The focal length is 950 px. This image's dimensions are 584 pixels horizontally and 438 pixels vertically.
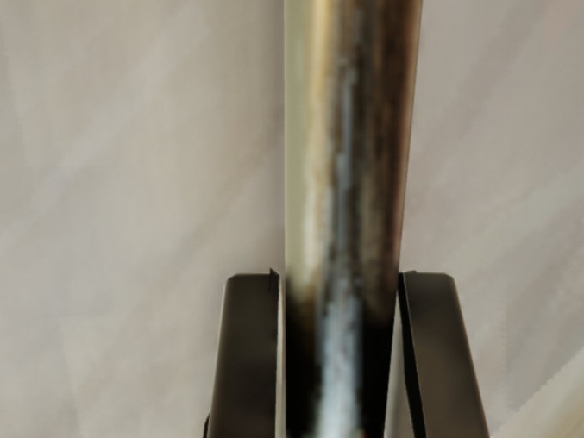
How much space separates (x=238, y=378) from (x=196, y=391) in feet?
0.139

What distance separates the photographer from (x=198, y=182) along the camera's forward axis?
0.118 metres

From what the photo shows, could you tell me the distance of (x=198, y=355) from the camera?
0.133m

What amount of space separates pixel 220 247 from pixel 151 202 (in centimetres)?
1.6

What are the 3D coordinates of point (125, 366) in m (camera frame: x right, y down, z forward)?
(-0.022, 0.019, 0.122)

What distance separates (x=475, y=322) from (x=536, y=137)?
0.042 metres

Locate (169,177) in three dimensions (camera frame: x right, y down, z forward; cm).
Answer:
(-1.5, -0.5, 11.3)

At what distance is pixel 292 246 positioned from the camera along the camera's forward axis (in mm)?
95

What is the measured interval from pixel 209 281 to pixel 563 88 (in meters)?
0.091

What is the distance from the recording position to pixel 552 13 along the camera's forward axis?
0.549 feet

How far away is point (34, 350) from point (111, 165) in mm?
23

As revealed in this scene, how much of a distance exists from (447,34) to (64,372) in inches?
2.98

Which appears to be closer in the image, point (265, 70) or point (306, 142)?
point (306, 142)

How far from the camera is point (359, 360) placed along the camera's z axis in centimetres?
10.1

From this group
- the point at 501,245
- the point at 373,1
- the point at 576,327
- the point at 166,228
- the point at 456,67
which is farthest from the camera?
the point at 576,327

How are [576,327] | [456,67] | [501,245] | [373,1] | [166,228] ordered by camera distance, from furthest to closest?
1. [576,327]
2. [501,245]
3. [456,67]
4. [166,228]
5. [373,1]

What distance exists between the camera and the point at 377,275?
95 mm

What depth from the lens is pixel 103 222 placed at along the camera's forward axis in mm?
108

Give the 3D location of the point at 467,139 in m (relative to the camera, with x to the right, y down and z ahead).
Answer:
(0.030, -0.014, 0.164)

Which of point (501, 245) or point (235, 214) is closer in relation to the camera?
point (235, 214)

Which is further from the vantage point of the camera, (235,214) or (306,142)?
(235,214)

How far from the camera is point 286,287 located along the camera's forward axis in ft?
0.329

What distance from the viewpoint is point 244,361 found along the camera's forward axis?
98mm
